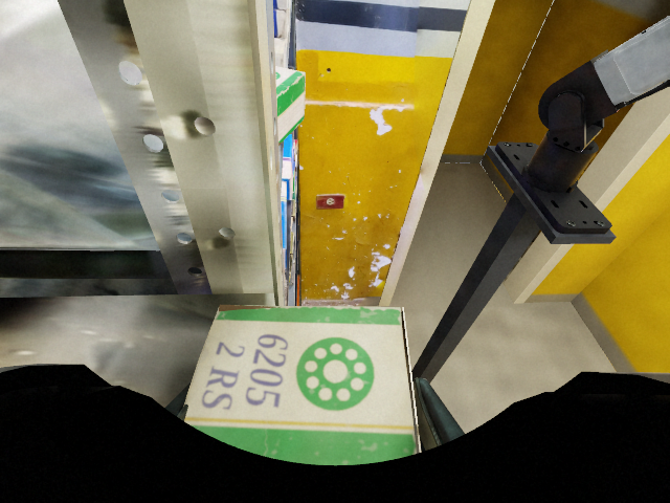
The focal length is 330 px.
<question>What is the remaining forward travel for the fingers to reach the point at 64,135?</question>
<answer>18.7 cm</answer>
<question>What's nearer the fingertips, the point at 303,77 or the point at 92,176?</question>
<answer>the point at 92,176</answer>
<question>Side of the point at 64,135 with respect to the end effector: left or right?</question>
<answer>left</answer>
